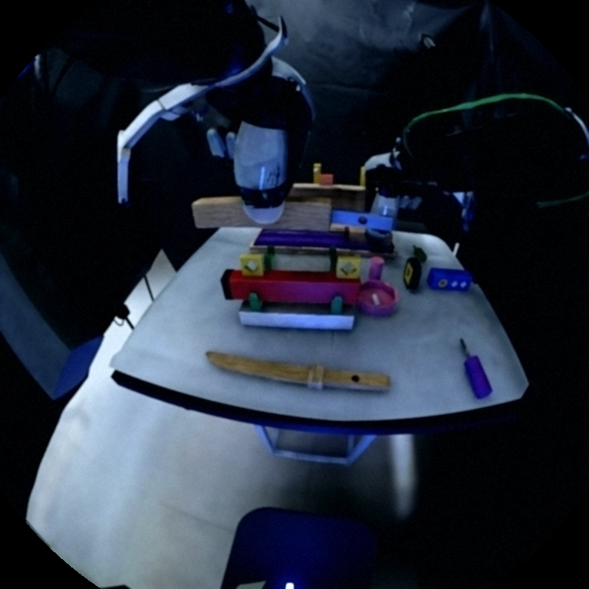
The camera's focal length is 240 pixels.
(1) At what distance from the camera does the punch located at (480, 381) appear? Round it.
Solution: About 0.18 metres
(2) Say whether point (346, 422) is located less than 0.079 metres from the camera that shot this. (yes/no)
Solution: No
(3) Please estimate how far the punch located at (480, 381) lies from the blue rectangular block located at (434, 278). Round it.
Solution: About 0.17 metres
